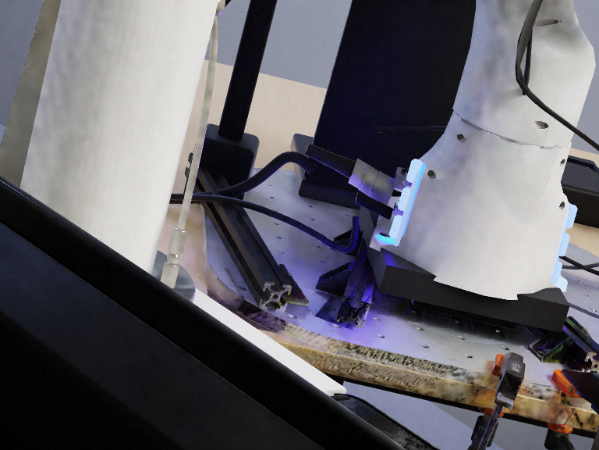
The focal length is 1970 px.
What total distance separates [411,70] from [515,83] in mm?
296

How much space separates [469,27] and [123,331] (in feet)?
4.709

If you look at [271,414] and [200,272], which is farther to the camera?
[200,272]

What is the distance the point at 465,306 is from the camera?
1.757 m

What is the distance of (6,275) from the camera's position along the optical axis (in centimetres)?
59.5

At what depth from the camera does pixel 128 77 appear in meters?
1.292

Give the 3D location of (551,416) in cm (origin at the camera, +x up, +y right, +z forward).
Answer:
(-16.6, 21.8, 171.5)

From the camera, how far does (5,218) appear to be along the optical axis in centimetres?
64.0

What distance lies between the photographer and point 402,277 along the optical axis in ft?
5.721

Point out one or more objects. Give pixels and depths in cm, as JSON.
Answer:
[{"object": "black cable", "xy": [254, 208], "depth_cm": 184.3}, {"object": "paper towel holder", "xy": [167, 275], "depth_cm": 137.5}]

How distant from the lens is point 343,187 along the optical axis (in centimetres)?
202.2

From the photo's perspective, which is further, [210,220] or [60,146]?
[210,220]

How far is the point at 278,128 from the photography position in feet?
7.544

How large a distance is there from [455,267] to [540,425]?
17.0 cm

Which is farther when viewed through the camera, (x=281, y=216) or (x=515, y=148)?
(x=281, y=216)

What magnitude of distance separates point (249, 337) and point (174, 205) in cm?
57.2

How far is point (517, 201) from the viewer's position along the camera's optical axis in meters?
1.733

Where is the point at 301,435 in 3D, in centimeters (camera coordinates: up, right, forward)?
(-5.7, 0.1, 53.8)
